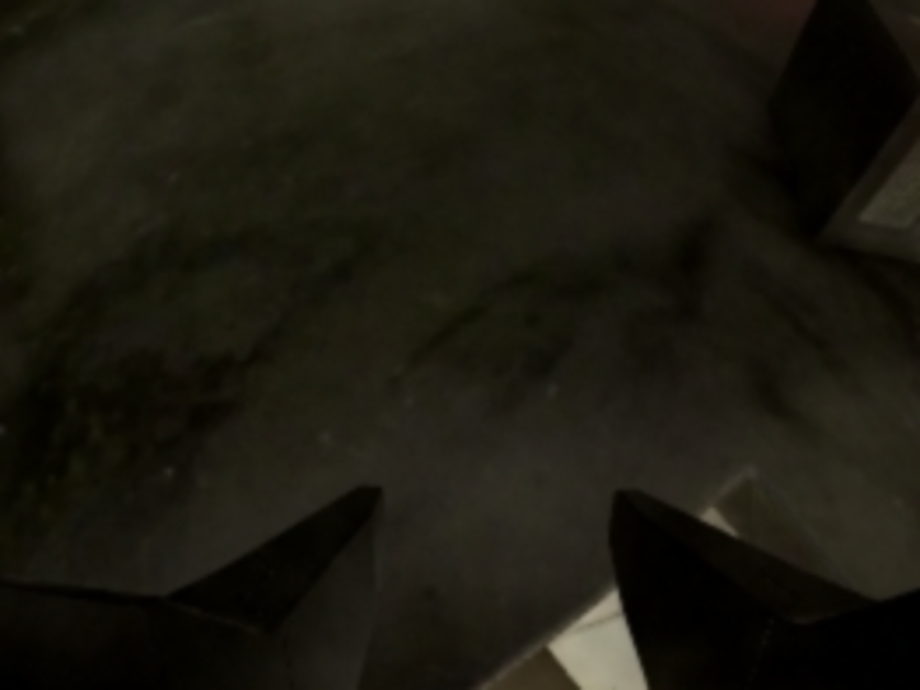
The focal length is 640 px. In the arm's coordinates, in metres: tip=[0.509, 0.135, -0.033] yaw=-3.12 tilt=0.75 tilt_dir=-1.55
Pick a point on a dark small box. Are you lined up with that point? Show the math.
Dark small box: at (914, 148)
Going straight down, the gripper lands at: (479, 574)
Error right in the image ~ 0.146 m
Error up in the image ~ 0.121 m
Image right, in the arm's axes = (cos(yaw), sin(yaw)) = (cos(-3.12), sin(-3.12)) = (-1.000, -0.022)
Image up, in the arm's axes = (-sin(yaw), cos(yaw)) = (0.022, -1.000)
Move = error right * image right + error up * image up = 0.146 * (-1.000, -0.022) + 0.121 * (0.022, -1.000) = (-0.143, -0.124) m
New position = tip + move = (0.509, 0.135) + (-0.143, -0.124) = (0.366, 0.011) m
Distance to move = sqrt((-0.143)**2 + (-0.124)**2) = 0.189 m
Lined up (within 0.02 m)? 0.189 >= 0.02, so no
